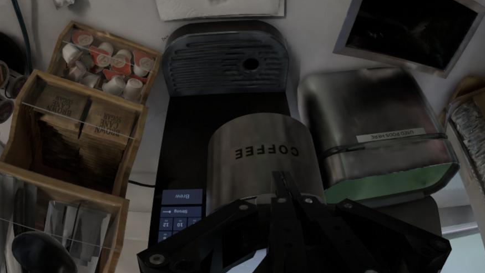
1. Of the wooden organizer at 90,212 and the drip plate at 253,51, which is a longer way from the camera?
the drip plate
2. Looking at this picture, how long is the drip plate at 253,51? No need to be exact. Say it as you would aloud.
twenty centimetres
